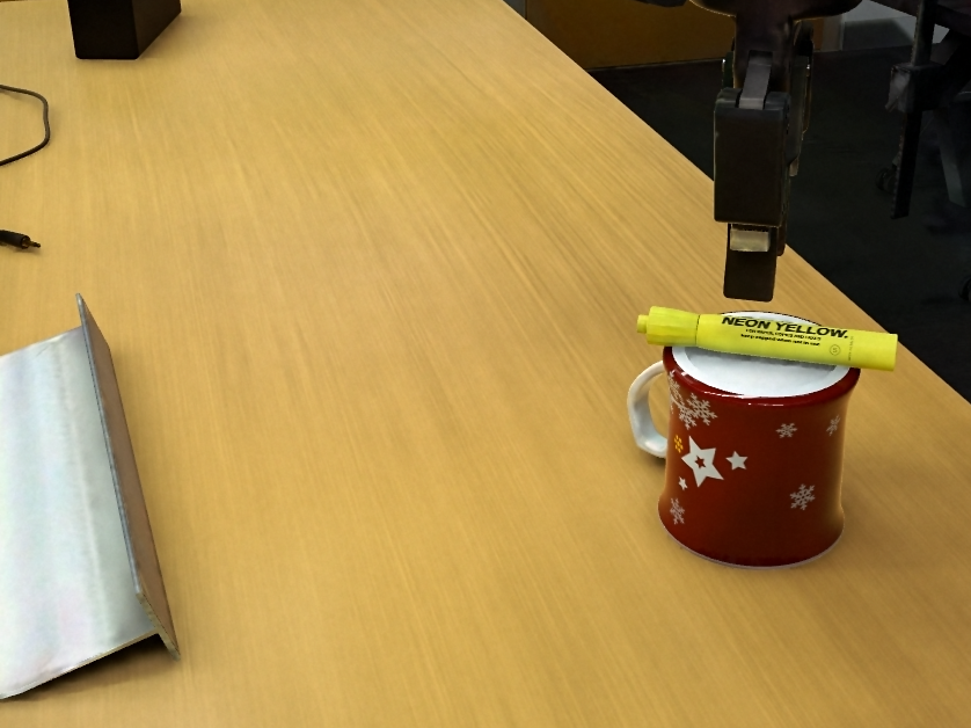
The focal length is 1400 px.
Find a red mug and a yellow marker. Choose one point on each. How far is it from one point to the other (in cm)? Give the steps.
Red mug: pixel (775, 480), depth: about 63.8 cm
Yellow marker: pixel (789, 344), depth: about 64.1 cm
Offset in the image plane: about 6.2 cm
Depth offset = 64.1 - 63.8 = 0.3 cm
Total distance = sqrt(offset in the image plane^2 + depth offset^2) = sqrt(6.2^2 + 0.3^2) = 6.2 cm
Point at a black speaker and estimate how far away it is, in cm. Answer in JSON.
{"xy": [140, 13], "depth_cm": 140.0}
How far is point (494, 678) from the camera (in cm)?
58.7
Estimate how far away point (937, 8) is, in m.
1.049
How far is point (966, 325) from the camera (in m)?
2.534
